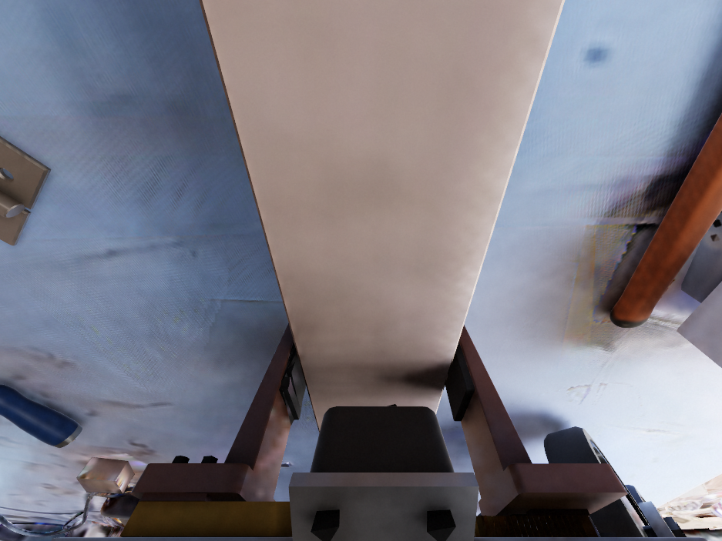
Q: In this picture, how far from the camera is the blue handled chisel at (1, 403), in centimeters? No need to be exact. Don't use digits.
A: Twenty-nine centimetres
Q: Judging from the image, how far is the blue handled chisel at (1, 403) from the small block at (112, 471), in centimeters? No need to be exact. Don't use digits.
A: Twenty-one centimetres
Q: which of the dark grey cable at (85, 514) and the surface at (313, 489) does the camera see from farther away
A: The dark grey cable at (85, 514)
Q: Compute the depth of the surface at (166, 520) in camera coordinates. Give it in centimeters. No need to be exact. Don't use digits.
A: Six centimetres
Q: Estimate the extra distance from the camera to the small block at (112, 471) compared with the surface at (239, 495). Give it in centimeters. No need to be exact. Don't use digits.
A: Thirty-four centimetres
Q: Is the surface at (154, 491) nearer the camera than the surface at (3, 178), or is it the reverse?
A: The surface at (154, 491)
Q: Check: the surface at (12, 166) nearer than 40 centimetres to camera?
A: Yep
